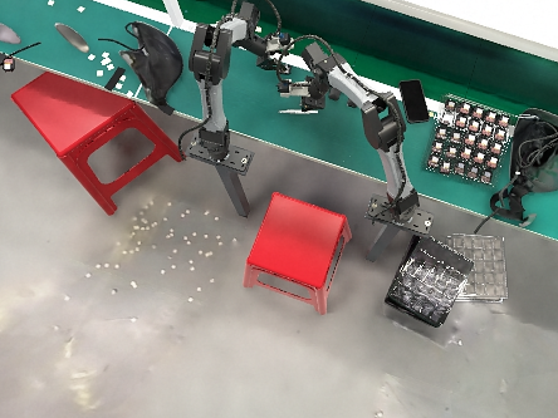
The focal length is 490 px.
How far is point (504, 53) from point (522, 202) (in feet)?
1.85

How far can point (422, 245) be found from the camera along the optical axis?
210.6 centimetres

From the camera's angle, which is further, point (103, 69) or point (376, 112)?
point (103, 69)

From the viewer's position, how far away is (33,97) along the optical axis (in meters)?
1.93

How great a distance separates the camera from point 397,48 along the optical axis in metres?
1.73

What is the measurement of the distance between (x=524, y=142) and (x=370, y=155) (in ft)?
1.61

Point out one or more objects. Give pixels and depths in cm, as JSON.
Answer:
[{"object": "clear plastic tray", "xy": [444, 144], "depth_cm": 159.4}, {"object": "red plastic stool", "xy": [84, 109], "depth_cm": 190.6}, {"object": "black bag", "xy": [537, 133], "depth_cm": 156.2}, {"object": "black phone", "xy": [416, 96], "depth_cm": 165.8}]

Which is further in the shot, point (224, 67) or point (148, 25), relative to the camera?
point (148, 25)

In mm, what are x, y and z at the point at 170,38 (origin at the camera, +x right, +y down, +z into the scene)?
(-375, -595, 1750)

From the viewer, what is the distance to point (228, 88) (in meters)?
1.71

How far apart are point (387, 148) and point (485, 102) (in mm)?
624

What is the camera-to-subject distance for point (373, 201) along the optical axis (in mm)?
1548

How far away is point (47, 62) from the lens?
176.5 cm

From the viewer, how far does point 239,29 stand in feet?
4.61

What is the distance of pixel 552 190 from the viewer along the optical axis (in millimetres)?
1538

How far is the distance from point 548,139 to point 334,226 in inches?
30.91

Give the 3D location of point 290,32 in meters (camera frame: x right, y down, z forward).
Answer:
(0.045, -0.635, 1.764)

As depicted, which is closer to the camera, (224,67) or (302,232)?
(224,67)
